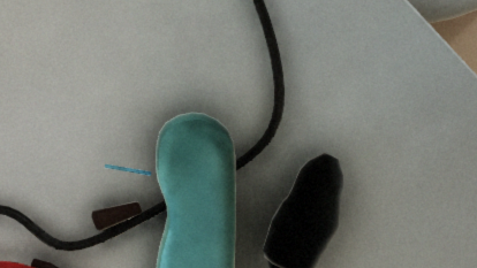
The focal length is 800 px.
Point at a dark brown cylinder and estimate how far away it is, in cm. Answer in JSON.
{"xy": [122, 214], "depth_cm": 27.3}
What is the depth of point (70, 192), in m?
0.278
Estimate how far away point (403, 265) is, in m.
0.283
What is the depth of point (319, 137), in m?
0.274
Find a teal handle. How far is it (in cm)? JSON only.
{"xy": [182, 180], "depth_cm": 25.4}
